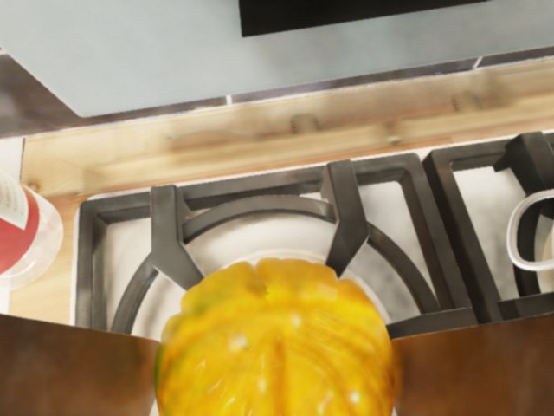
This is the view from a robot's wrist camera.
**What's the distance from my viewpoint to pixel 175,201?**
Roughly 131 mm.

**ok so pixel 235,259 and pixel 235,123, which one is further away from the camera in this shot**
Pixel 235,123, I'd say.

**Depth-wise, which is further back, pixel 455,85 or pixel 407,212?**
My answer is pixel 455,85.

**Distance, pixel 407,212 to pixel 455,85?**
Roughly 84 mm.

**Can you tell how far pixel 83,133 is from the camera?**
It's about 179 mm away.

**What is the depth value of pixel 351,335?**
82 mm.

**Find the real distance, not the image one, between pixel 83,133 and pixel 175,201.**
Around 82 mm.

